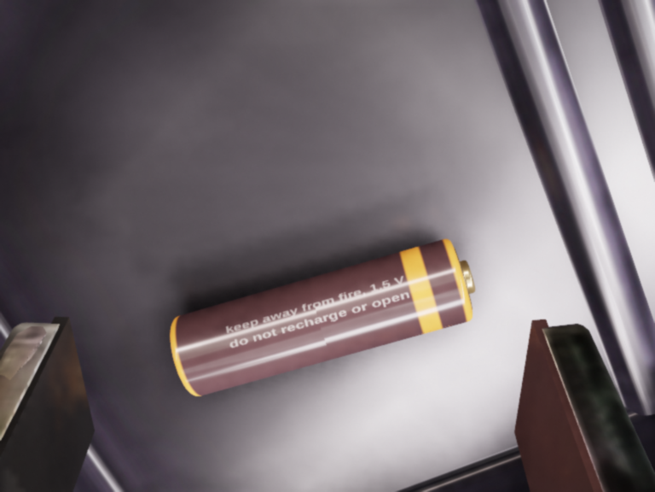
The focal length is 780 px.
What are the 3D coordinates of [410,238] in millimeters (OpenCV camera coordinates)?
(14, -1, 135)

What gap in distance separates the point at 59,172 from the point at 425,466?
0.09 m

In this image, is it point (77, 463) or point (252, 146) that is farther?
point (252, 146)

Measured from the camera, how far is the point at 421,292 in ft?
0.40

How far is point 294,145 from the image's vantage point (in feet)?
0.42

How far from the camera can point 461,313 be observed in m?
0.12

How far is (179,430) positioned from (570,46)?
0.321ft

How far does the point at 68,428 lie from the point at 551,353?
0.06 m

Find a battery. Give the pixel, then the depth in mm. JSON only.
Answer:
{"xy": [388, 289], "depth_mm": 124}

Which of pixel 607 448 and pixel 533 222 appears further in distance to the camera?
pixel 533 222

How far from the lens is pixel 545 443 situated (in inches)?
3.86

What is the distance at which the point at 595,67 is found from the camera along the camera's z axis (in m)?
0.12

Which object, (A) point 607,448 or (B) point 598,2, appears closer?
(A) point 607,448

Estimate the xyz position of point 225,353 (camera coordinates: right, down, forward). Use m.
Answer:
(-0.016, 0.017, 0.126)

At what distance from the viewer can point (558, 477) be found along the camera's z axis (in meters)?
0.09

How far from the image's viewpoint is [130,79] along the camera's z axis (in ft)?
0.41

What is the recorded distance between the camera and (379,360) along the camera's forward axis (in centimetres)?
14.4
